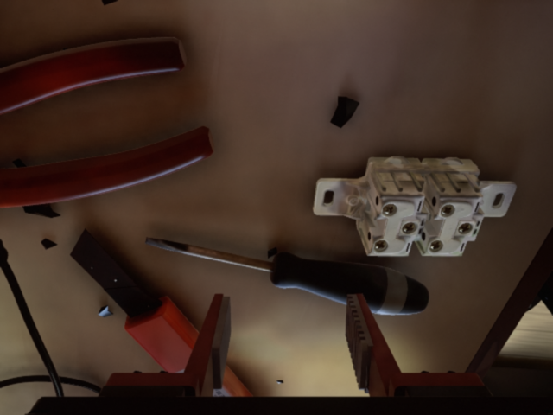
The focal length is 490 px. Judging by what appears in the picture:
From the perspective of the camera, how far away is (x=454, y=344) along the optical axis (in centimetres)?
30.6

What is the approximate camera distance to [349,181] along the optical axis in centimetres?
22.3

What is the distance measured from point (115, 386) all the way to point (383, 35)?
0.157 m

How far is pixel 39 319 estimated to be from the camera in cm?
26.5

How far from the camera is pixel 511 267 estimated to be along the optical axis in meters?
0.272

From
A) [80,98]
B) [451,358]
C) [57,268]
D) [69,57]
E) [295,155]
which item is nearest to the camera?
[69,57]

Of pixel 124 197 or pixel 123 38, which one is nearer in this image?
pixel 123 38

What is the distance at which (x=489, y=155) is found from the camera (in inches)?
9.02

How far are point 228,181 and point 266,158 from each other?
0.068 feet

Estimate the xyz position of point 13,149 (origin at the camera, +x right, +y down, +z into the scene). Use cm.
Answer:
(-11.1, -2.5, 20.8)

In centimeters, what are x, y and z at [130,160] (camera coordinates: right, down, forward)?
(-5.9, -1.9, 19.8)

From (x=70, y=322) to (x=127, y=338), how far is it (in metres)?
0.032

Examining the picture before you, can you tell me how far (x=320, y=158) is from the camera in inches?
8.77

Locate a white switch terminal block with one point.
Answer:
(435, 215)

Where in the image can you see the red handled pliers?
(57,188)

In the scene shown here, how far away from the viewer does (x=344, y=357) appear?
0.304 metres

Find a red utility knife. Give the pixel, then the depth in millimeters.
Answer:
(174, 347), 264 millimeters

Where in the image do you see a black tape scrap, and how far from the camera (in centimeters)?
(45, 212), 22.4 centimeters

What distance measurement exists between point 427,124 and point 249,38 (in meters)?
0.087

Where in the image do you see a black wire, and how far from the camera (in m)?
[8,381], 0.275 m

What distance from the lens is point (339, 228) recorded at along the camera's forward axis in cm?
24.6

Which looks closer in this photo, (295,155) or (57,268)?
(295,155)
